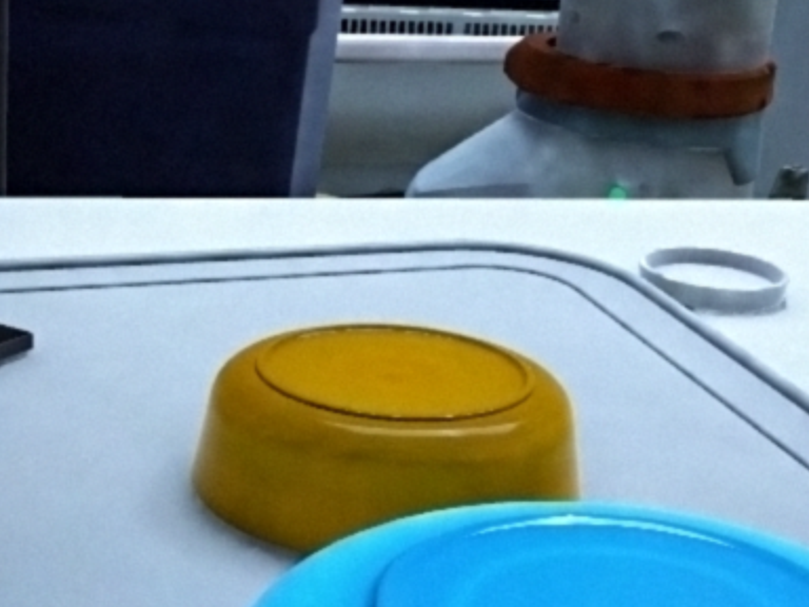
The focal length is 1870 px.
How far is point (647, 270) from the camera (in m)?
0.528
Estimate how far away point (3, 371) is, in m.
0.415
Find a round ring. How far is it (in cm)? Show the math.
Location: (732, 291)
Edge pixels: (638, 268), (787, 289)
Apparent size = sqrt((787 - 638)**2 + (289 - 268)**2) = 150 px
Actual size ~ 4.3 cm
Distance = focal length * actual size / apparent size = 1870 * 4.3 / 150 = 53.6 cm
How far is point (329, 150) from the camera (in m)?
1.706
